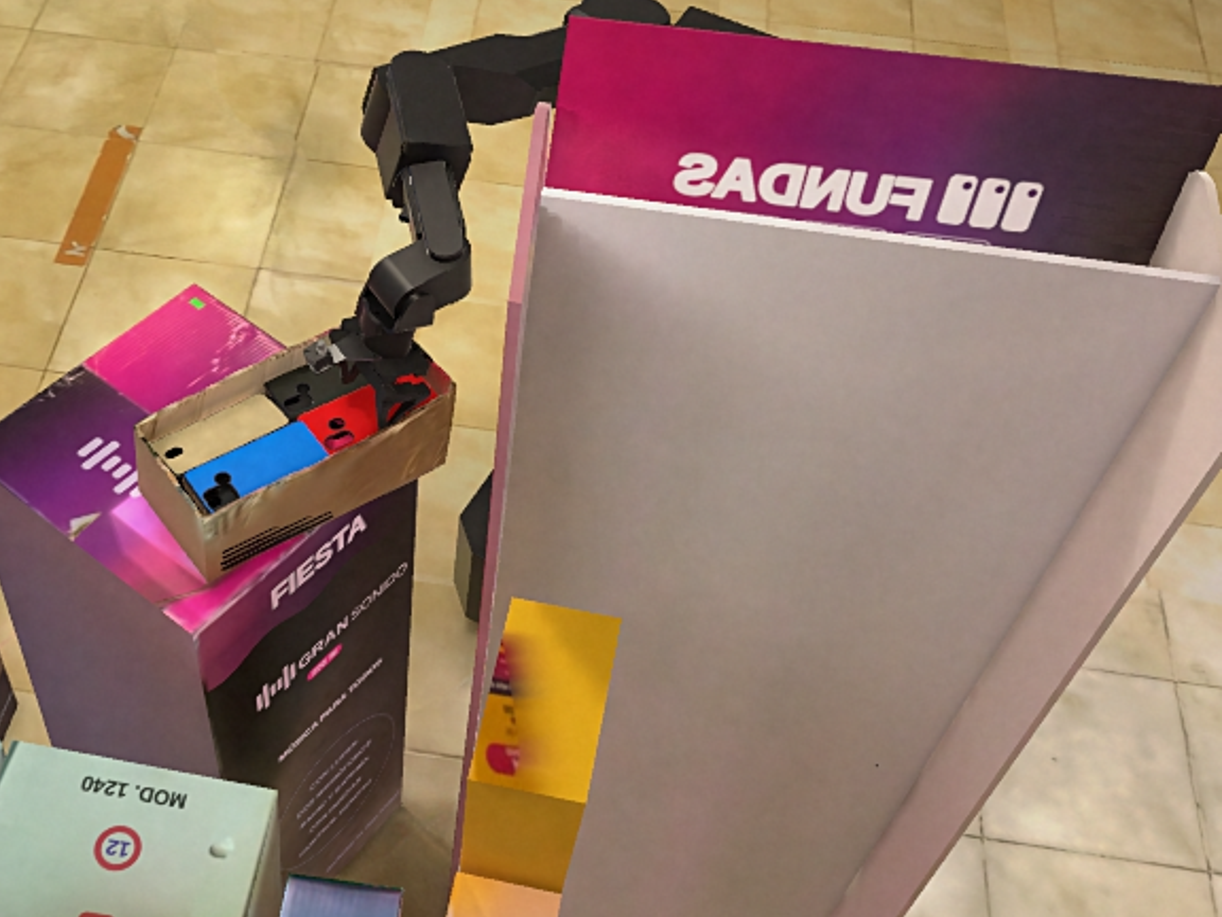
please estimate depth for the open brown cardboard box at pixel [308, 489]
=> That's 1.81 meters.
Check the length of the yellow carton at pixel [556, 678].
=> It measures roughly 0.27 meters.
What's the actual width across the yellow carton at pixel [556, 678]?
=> Best guess: 0.10 meters.
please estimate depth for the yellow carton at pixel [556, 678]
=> 1.40 meters, roughly.
